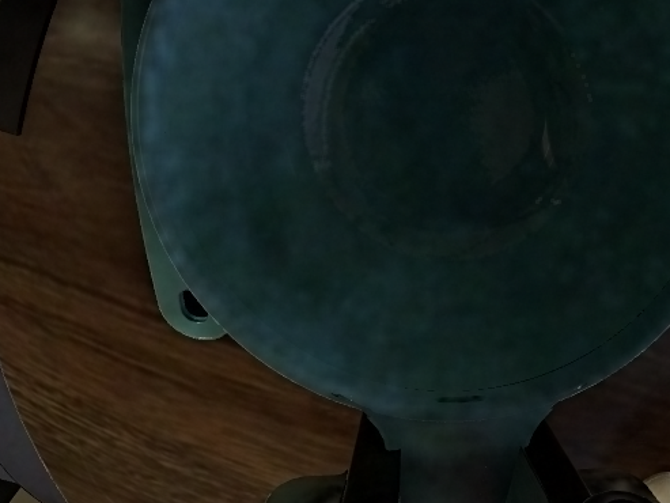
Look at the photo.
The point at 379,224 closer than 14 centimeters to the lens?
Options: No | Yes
Yes
